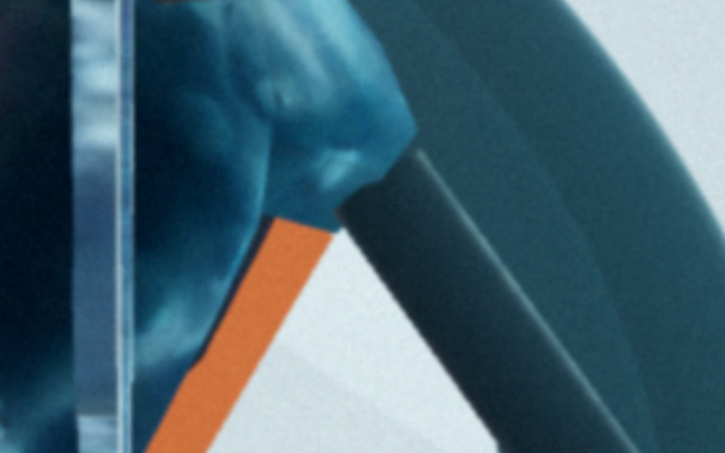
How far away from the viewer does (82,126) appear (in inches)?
4.50

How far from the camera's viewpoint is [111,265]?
115 mm

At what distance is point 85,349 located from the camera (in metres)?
0.116

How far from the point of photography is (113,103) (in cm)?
11.4

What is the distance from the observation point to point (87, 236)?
11.6 cm

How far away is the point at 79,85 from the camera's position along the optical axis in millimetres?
114

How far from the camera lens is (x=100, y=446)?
0.408ft

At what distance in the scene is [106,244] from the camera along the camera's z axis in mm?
116

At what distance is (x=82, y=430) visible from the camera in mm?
123
